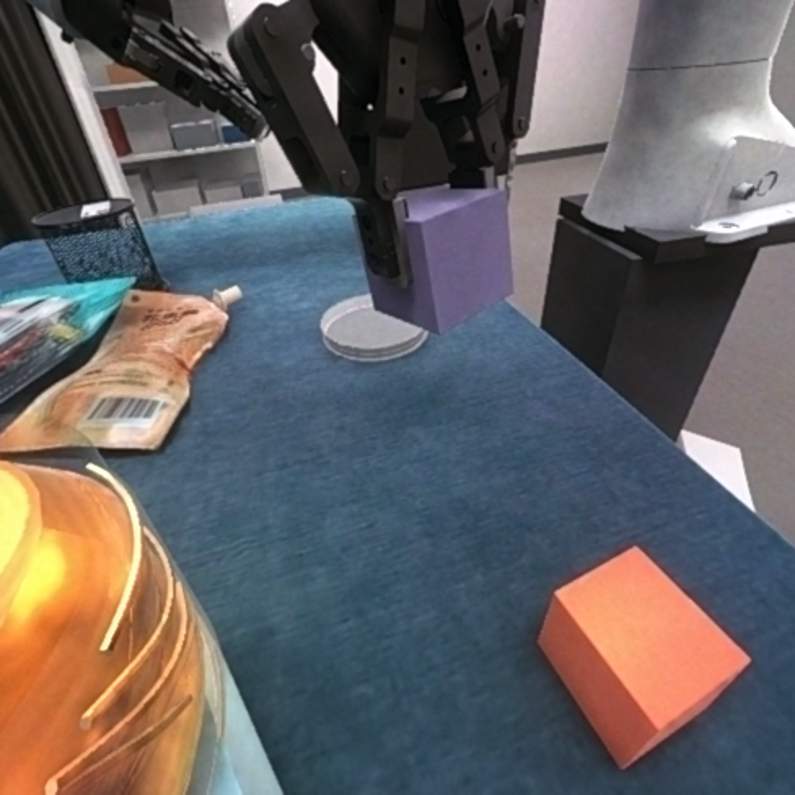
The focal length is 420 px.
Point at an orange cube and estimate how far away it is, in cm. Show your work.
Location: (595, 629)
Opposite edges: (571, 693), (693, 604)
Size in pixels = sqrt((693 - 571)^2 + (693 - 604)^2) = 151 px
Actual size ≈ 4.8 cm
Depth = focal length * actual size / size in pixels = 420 * 4.8 / 151 = 13.4 cm
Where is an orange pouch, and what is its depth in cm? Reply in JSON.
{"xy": [145, 406], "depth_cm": 26.4}
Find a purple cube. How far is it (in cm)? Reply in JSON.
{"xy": [455, 272], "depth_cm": 17.8}
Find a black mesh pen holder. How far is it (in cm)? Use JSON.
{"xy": [101, 214], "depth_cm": 37.2}
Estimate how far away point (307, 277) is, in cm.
43.8
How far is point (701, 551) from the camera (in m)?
0.171
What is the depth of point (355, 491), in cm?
21.1
